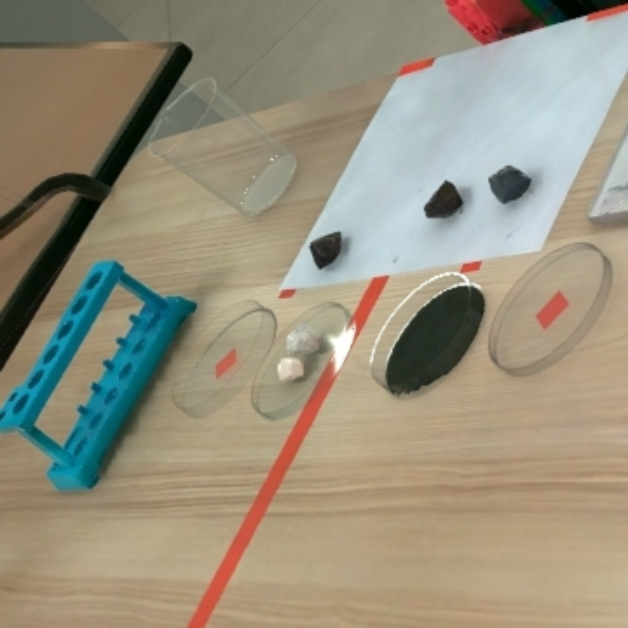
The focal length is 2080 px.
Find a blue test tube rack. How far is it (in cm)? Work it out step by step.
Position in the image: (157, 321)
Endpoints: (45, 453), (141, 284)
Size in the image = sqrt((141 - 45)^2 + (453 - 284)^2) = 194 px
True size: about 15.0 cm
Depth = focal length * true size / size in the image = 2080 * 15.0 / 194 = 160.8 cm
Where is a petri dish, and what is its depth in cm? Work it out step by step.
Position in the image: (414, 368)
Endpoints: (385, 390), (471, 282)
Size in the image = sqrt((471 - 385)^2 + (390 - 282)^2) = 138 px
True size: about 8.5 cm
Depth = focal length * true size / size in the image = 2080 * 8.5 / 138 = 128.1 cm
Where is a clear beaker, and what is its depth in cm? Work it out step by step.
Position in the image: (231, 157)
Endpoints: (169, 104), (273, 203)
Size in the image = sqrt((273 - 169)^2 + (203 - 104)^2) = 144 px
True size: about 11.5 cm
Depth = focal length * true size / size in the image = 2080 * 11.5 / 144 = 166.1 cm
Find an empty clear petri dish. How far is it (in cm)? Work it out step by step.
Position in the image: (569, 292)
Endpoints: (495, 365), (607, 253)
Size in the image = sqrt((607 - 495)^2 + (365 - 253)^2) = 158 px
True size: about 9.6 cm
Depth = focal length * true size / size in the image = 2080 * 9.6 / 158 = 126.4 cm
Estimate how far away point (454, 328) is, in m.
1.30
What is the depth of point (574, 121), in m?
1.36
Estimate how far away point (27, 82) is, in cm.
222.1
